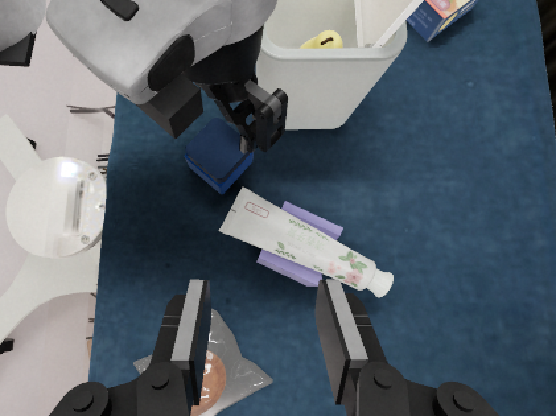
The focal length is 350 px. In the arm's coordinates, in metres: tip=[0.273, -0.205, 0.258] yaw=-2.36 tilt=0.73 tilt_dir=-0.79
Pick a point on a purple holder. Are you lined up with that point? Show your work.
Purple holder: pixel (278, 264)
Spot straight below the gripper: (251, 292)
Offset right in the picture ≈ 0.027 m
Offset up in the picture ≈ 0.031 m
Picture right, in the arm's axes = (cos(yaw), sin(yaw)) = (cos(-2.36), sin(-2.36)) = (-0.710, -0.704)
Picture up, in the arm's axes = (-sin(yaw), cos(yaw)) = (0.704, -0.710)
Move = offset right · picture right + offset up · picture up = 0.027 · (-0.710, -0.704) + 0.031 · (0.704, -0.710) = (0.003, -0.041) m
New position = tip + move = (0.273, -0.205) + (0.003, -0.041) = (0.276, -0.246) m
Length of the move = √(0.003² + (-0.041)²) = 0.041 m
Lined up (within 0.02 m)? 0.041 ≥ 0.02, so no
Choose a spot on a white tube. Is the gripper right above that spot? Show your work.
White tube: pixel (309, 244)
Spot straight below the gripper: (251, 292)
Offset right in the picture ≈ 0.061 m
Offset up in the picture ≈ 0.052 m
Picture right, in the arm's axes = (cos(yaw), sin(yaw)) = (cos(-2.36), sin(-2.36)) = (-0.710, -0.704)
Picture up, in the arm's axes = (-sin(yaw), cos(yaw)) = (0.704, -0.710)
Move = offset right · picture right + offset up · picture up = 0.061 · (-0.710, -0.704) + 0.052 · (0.704, -0.710) = (-0.007, -0.080) m
New position = tip + move = (0.273, -0.205) + (-0.007, -0.080) = (0.266, -0.285) m
Length of the move = √((-0.007)² + (-0.080)²) = 0.080 m
Lined up (within 0.02 m)? 0.080 ≥ 0.02, so no
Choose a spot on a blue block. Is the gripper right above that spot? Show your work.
Blue block: pixel (227, 164)
Spot straight below the gripper: (251, 292)
Offset right in the picture ≈ -0.029 m
Offset up in the picture ≈ 0.150 m
Picture right, in the arm's axes = (cos(yaw), sin(yaw)) = (cos(-2.36), sin(-2.36)) = (-0.710, -0.704)
Picture up, in the arm's axes = (-sin(yaw), cos(yaw)) = (0.704, -0.710)
Move = offset right · picture right + offset up · picture up = -0.029 · (-0.710, -0.704) + 0.150 · (0.704, -0.710) = (0.126, -0.086) m
New position = tip + move = (0.273, -0.205) + (0.126, -0.086) = (0.399, -0.291) m
Length of the move = √(0.126² + (-0.086)²) = 0.153 m
Lined up (within 0.02 m)? 0.153 ≥ 0.02, so no
